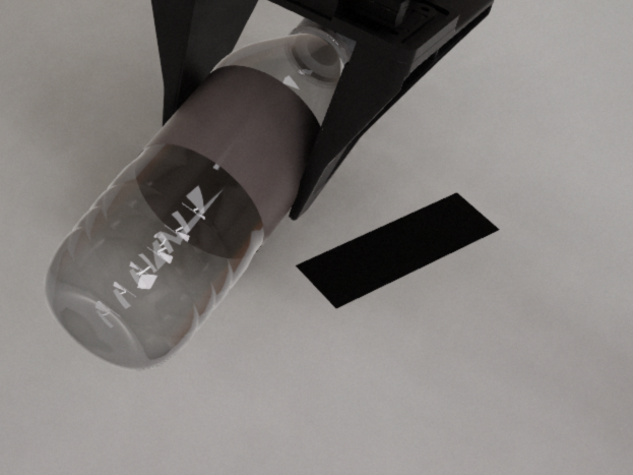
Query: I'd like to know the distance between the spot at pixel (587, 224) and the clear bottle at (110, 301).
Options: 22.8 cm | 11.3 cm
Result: 22.8 cm
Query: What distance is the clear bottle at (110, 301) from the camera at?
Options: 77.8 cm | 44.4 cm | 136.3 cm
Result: 44.4 cm
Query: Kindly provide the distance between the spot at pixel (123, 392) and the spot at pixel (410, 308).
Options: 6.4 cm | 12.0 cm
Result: 12.0 cm
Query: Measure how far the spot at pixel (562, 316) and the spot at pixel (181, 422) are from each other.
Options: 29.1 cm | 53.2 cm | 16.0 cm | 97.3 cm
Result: 16.0 cm
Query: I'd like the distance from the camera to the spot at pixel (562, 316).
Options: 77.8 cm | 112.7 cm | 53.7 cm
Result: 53.7 cm
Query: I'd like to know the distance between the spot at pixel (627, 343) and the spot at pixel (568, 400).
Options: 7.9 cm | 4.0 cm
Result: 4.0 cm
